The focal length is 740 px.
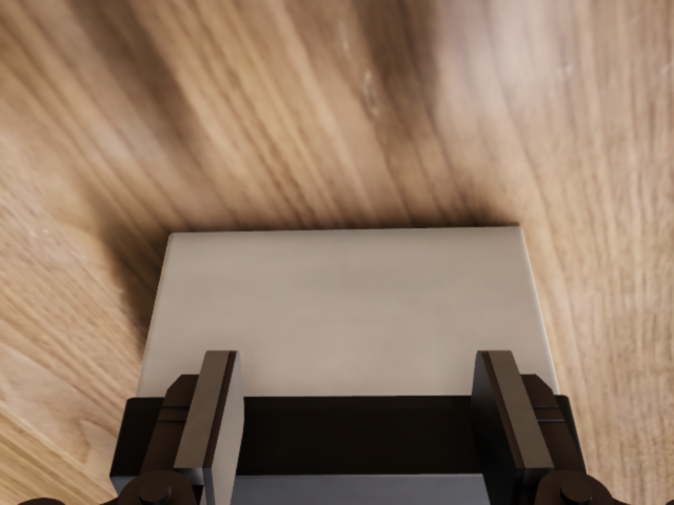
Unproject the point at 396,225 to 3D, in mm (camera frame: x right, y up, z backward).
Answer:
(18, 8, -231)

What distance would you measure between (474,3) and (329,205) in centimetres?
7.4

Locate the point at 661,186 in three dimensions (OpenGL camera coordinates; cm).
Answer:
(9.6, 1.9, -22.0)

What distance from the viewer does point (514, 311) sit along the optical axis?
0.208 meters

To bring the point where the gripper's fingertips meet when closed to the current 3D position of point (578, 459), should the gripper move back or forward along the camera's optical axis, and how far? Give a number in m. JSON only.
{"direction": "back", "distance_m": 0.027}

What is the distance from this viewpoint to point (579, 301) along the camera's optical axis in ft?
0.847

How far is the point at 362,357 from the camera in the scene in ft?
0.650

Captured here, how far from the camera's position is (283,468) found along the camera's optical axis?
6.91 inches

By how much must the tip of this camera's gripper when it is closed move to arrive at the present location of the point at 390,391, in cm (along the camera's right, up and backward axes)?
(0.9, -0.5, -2.7)

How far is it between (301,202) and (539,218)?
0.240 ft

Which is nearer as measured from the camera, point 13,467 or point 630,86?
point 630,86

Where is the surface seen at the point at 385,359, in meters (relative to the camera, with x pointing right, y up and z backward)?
(0.013, -0.028, -0.198)

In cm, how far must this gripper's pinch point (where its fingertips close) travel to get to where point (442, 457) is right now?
3.1

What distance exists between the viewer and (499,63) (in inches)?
7.43

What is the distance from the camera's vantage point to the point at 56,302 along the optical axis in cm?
25.7

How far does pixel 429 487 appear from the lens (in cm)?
17.9

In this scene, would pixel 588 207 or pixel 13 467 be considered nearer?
pixel 588 207

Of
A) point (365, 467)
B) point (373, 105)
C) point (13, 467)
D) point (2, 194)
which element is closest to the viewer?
point (365, 467)

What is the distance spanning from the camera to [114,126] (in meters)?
0.203

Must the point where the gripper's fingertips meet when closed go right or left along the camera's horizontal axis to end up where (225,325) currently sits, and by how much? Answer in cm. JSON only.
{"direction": "left", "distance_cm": 3.5}

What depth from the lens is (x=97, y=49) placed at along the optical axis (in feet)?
0.608

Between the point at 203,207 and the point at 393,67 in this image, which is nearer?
the point at 393,67

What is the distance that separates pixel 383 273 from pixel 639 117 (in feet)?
0.269

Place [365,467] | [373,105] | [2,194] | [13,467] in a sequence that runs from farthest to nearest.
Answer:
1. [13,467]
2. [2,194]
3. [373,105]
4. [365,467]

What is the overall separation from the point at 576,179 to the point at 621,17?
0.052 meters

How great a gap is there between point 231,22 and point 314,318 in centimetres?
8.1

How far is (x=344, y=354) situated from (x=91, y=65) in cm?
9.9
